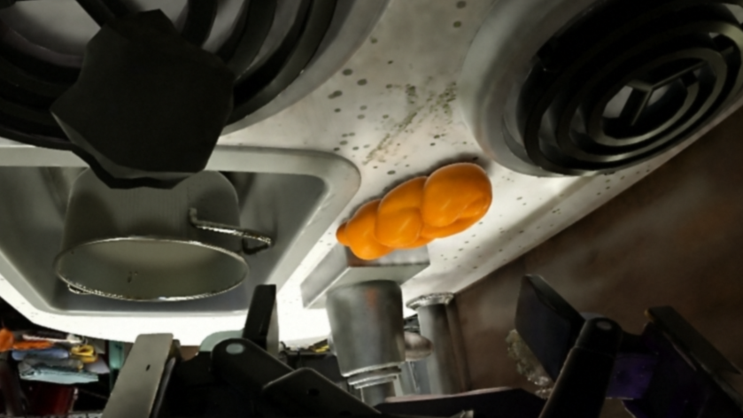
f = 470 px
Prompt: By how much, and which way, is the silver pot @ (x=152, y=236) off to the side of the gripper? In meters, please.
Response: With respect to the gripper tips, the lateral displacement of the silver pot @ (x=152, y=236) is 0.114 metres to the left.

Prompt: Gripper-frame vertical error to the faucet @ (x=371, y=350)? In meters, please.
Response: In the gripper frame, the vertical correction needed to align with the faucet @ (x=371, y=350) is 0.073 metres down.

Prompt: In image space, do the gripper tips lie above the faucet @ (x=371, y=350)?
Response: Yes.

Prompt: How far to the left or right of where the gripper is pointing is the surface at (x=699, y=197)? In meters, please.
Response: The left/right gap between the gripper fingers and the surface at (x=699, y=197) measures 0.171 metres to the right.

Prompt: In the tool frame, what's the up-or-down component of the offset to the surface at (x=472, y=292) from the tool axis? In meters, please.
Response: From the hand camera's perspective, the surface at (x=472, y=292) is offset from the gripper centerline by 0.108 metres down.

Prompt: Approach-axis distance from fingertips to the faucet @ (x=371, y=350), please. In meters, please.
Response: Along the tool axis, the faucet @ (x=371, y=350) sits beyond the tool tip by 0.063 metres.

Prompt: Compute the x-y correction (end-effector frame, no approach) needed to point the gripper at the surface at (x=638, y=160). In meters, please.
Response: The alignment correction needed for the surface at (x=638, y=160) in the tool frame is 0.105 metres to the right and 0.047 metres up.

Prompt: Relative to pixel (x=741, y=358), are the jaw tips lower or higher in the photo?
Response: In the photo, the jaw tips appear higher than pixel (x=741, y=358).

